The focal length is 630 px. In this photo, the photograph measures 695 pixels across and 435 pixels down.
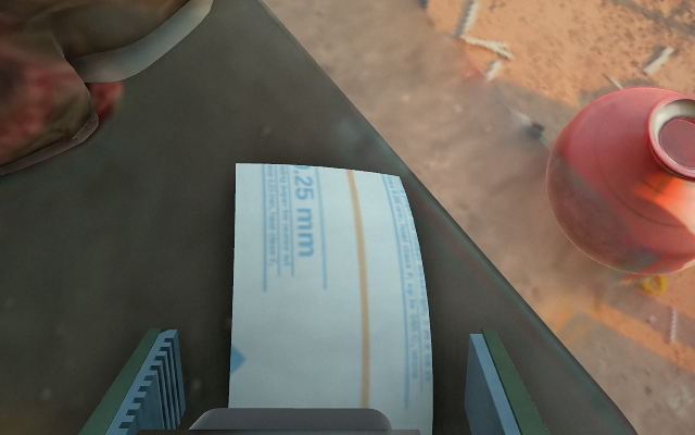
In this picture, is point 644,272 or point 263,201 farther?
point 644,272

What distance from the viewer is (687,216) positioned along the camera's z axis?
0.988 m

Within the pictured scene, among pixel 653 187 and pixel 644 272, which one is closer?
pixel 653 187

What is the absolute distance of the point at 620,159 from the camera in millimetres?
1008

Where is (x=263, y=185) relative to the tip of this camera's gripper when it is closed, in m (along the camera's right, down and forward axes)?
(-0.017, -0.049, 0.015)

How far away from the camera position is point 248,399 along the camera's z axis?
16.2cm

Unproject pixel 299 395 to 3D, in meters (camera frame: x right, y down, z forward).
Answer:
(-0.012, 0.045, 0.161)

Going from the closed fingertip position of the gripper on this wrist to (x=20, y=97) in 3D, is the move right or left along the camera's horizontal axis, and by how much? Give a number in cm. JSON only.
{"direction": "left", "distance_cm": 8.9}

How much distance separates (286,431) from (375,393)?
4.15 inches

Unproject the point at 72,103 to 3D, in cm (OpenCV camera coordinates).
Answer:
(-8.4, -3.5, 19.2)

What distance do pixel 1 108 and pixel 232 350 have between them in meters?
0.099

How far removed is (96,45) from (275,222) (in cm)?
9.4

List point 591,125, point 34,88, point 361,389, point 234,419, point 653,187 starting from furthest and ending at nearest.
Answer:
point 591,125, point 653,187, point 34,88, point 361,389, point 234,419

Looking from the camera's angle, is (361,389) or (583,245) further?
(583,245)

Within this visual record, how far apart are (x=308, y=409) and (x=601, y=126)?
3.538ft

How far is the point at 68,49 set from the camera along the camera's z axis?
206 millimetres

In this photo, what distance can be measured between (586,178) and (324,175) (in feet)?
3.066

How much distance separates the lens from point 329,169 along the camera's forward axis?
18.8 centimetres

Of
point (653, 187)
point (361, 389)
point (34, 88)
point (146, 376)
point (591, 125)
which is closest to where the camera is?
point (146, 376)

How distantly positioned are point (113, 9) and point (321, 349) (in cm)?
12.3

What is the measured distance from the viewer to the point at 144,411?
13.5 cm

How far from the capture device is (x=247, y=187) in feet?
0.586

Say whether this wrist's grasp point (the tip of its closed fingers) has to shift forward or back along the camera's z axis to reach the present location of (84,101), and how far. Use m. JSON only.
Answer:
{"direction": "forward", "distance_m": 0.032}

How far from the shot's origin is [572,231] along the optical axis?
1.075m

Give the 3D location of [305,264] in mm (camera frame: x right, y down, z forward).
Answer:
(-11, 13, 168)

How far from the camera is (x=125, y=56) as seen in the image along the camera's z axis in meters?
0.213

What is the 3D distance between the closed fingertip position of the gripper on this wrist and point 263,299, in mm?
24
